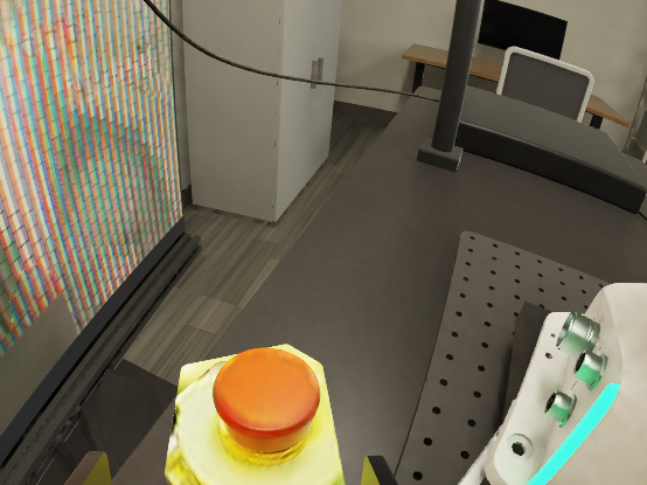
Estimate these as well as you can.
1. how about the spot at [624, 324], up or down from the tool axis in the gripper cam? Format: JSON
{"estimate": "up"}
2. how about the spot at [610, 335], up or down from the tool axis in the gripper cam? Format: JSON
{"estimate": "up"}
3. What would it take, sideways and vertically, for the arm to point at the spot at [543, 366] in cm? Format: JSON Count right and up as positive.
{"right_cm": 18.0, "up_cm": 0.4}
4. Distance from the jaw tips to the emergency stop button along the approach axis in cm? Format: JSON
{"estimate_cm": 1.0}
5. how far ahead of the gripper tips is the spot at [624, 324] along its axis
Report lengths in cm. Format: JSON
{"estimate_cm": 1.2}
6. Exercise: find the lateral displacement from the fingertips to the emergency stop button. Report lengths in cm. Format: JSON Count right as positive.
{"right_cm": 1.4}
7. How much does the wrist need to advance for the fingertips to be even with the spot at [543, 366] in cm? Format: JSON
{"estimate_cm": 8.3}
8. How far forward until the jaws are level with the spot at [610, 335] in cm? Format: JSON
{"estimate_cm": 2.0}
